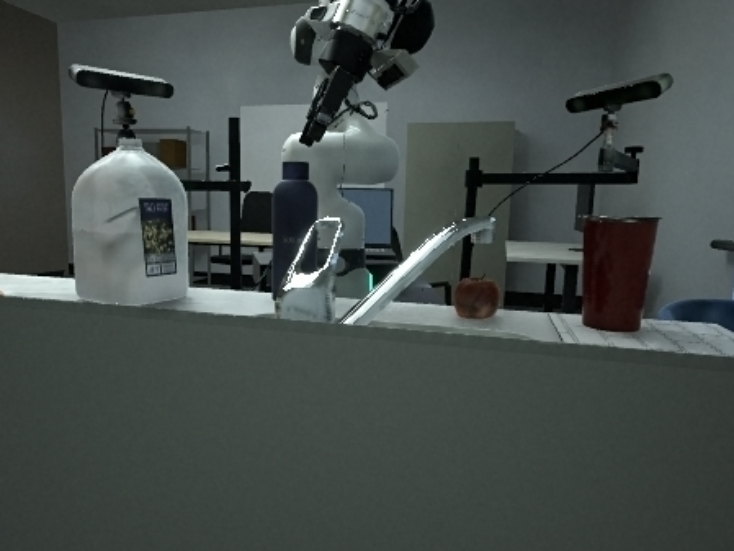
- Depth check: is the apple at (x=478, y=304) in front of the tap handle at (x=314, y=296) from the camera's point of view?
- No
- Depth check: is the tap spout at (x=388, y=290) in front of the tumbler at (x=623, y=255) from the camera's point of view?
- Yes
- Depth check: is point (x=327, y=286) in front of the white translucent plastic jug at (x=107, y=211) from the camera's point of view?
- Yes
